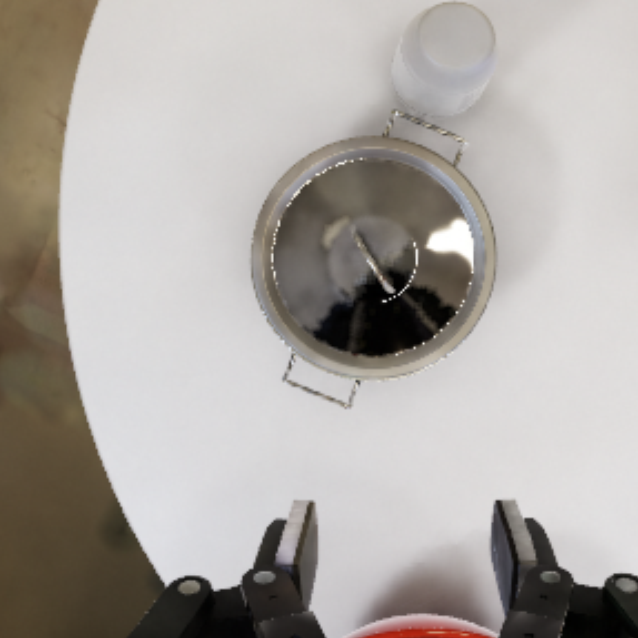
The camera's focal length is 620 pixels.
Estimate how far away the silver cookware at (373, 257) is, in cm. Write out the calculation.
Actual size ≈ 10.1 cm
Edges: (287, 344), (460, 171)
Apparent size = √((460 − 287)² + (344 − 171)²) = 245 px
Depth = focal length × actual size / apparent size = 620 × 10.1 / 245 = 25.6 cm
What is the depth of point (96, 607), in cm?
124.2
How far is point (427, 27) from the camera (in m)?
0.189
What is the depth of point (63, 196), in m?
0.273
